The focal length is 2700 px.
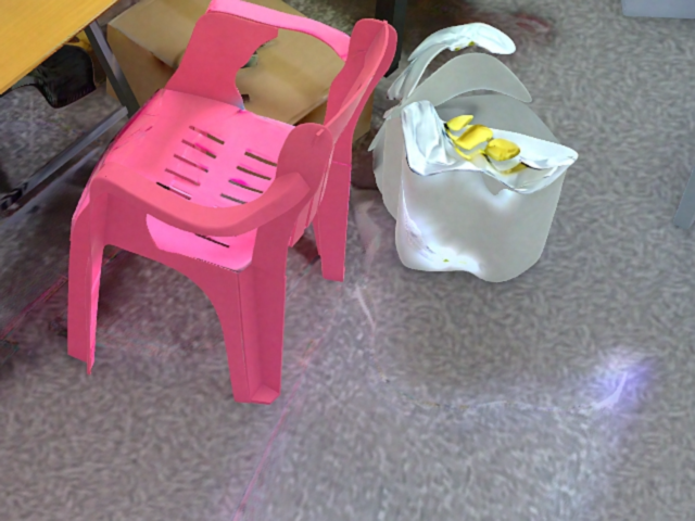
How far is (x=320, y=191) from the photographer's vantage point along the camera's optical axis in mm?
4549

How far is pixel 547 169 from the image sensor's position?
15.493 feet

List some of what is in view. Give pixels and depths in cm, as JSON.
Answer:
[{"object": "white container", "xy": [498, 216], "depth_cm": 473.6}, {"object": "pink chair", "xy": [149, 148], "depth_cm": 463.5}]

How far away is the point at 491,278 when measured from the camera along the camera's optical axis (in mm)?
4862

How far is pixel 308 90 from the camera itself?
16.204 feet

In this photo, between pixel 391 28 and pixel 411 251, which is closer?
pixel 391 28

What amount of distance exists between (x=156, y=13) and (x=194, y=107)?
40.8 centimetres

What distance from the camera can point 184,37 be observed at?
5.010 m

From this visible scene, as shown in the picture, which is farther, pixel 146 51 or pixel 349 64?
pixel 146 51

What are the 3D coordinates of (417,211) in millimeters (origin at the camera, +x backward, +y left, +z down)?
(-4751, -123, -87)

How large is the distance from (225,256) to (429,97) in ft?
1.913

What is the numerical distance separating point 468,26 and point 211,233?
77.3 centimetres

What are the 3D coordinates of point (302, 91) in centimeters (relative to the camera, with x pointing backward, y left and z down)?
(-493.6, 8.2, -30.8)

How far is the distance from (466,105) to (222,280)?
2.408ft

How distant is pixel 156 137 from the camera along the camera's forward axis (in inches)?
183.17

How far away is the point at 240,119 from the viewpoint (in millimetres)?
4693

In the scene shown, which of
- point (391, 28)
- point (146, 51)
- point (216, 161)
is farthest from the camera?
point (146, 51)

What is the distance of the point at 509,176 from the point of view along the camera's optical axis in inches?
187.05
